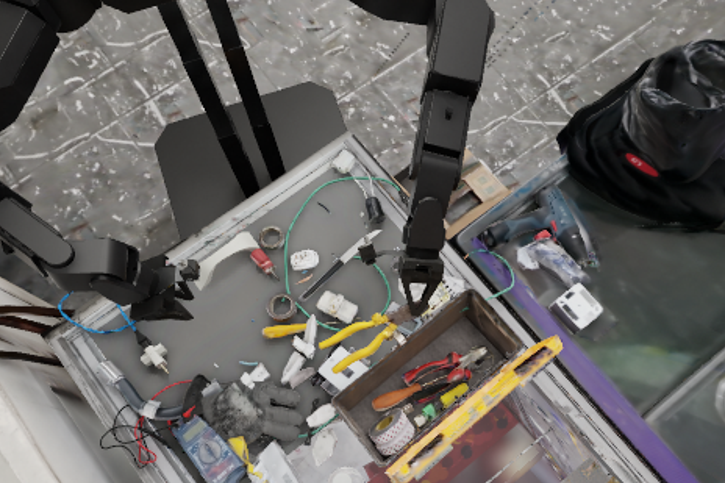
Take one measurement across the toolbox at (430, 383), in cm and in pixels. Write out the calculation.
Real span ≈ 34.5 cm
Edges: (361, 445), (504, 319)
Span in pixels = sqrt((504 - 361)^2 + (445 - 319)^2) = 191 px
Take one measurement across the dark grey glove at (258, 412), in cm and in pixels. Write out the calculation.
Real span ≈ 22.6 cm
Edges: (183, 404), (303, 417)
Span in pixels = sqrt((303 - 183)^2 + (417 - 404)^2) = 121 px
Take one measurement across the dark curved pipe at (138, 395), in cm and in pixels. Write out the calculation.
Real span ≈ 18.9 cm
Edges: (95, 369), (176, 418)
Span in pixels = sqrt((176 - 95)^2 + (418 - 369)^2) = 95 px
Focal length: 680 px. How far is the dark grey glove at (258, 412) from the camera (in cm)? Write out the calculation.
Depth = focal length * real span / span in pixels = 680 * 22.6 / 121 = 127.0 cm
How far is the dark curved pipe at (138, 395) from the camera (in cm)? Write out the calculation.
Depth = focal length * real span / span in pixels = 680 * 18.9 / 95 = 135.3 cm
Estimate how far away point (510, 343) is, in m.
1.25
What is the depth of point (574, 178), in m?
1.48
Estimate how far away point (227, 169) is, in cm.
216.1
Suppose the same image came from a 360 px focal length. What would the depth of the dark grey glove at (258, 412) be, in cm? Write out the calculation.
Depth = focal length * real span / span in pixels = 360 * 22.6 / 121 = 67.2 cm
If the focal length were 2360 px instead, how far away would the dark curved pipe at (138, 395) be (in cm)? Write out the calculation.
Depth = focal length * real span / span in pixels = 2360 * 18.9 / 95 = 469.5 cm
